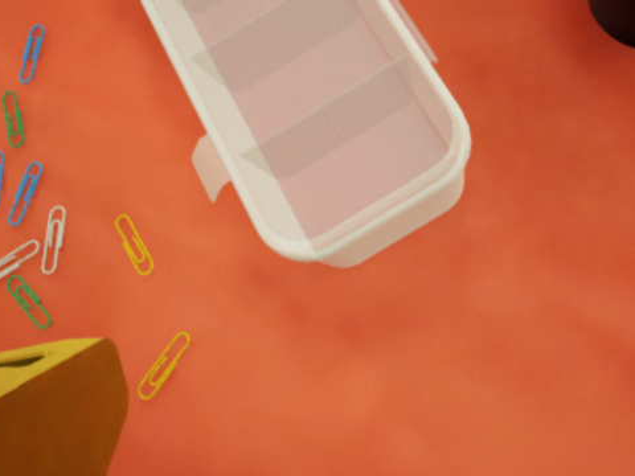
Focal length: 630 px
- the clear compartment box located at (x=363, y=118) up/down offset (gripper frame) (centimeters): 1.1 down
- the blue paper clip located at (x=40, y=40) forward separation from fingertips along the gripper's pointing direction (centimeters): 27.8
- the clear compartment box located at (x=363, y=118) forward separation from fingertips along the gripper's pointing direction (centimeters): 14.8
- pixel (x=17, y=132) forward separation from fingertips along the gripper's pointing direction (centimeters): 24.2
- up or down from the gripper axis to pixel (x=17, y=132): down
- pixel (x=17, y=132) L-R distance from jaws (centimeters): 20.8 to the left
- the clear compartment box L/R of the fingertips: left
